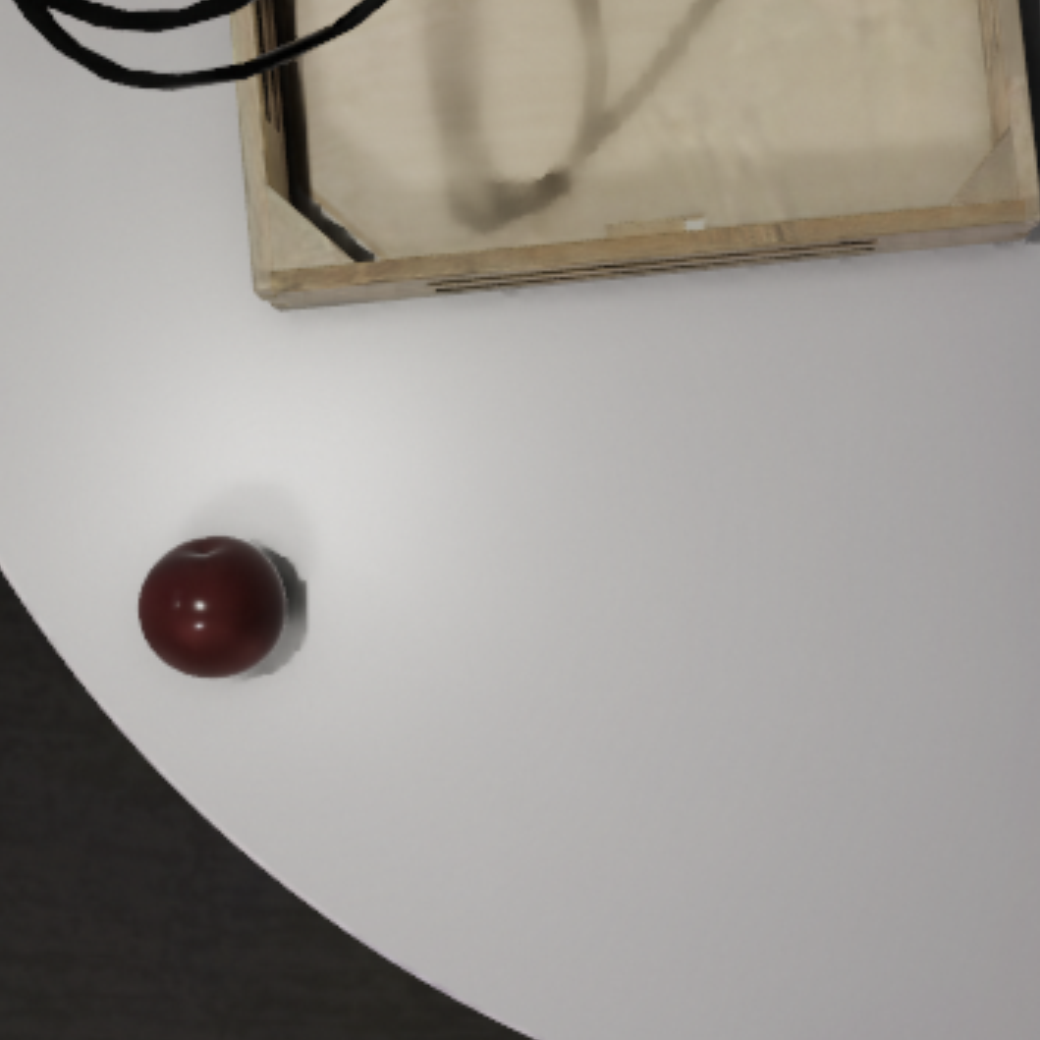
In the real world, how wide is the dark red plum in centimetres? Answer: Roughly 5.3 cm
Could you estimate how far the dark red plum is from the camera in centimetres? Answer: Roughly 82.3 cm
